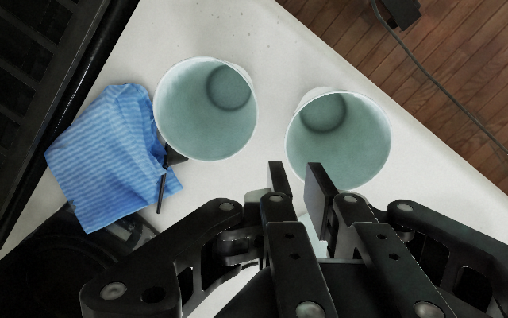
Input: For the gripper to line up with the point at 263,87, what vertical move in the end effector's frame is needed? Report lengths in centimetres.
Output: up by 0.4 centimeters
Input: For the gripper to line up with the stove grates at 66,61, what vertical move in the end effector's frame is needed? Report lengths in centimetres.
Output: up by 3.4 centimeters
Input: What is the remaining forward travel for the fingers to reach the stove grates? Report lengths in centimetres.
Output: approx. 24.2 centimeters
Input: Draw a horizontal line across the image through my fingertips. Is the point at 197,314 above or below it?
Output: below
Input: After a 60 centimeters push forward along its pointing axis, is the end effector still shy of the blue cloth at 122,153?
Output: nope
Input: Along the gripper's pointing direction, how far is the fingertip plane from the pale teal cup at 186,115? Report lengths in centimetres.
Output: approx. 17.9 centimeters
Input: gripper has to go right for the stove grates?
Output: nope
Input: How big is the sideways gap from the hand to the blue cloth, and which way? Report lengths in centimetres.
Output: left by 17.6 centimeters
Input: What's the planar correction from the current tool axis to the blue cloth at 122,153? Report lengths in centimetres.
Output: left by 17.6 centimeters, down by 8.2 centimeters
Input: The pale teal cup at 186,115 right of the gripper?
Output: nope
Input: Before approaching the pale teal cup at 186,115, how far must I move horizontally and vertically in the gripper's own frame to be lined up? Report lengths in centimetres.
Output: left by 7.9 centimeters, down by 1.2 centimeters
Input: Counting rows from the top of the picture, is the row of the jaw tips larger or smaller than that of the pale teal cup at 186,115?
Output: larger
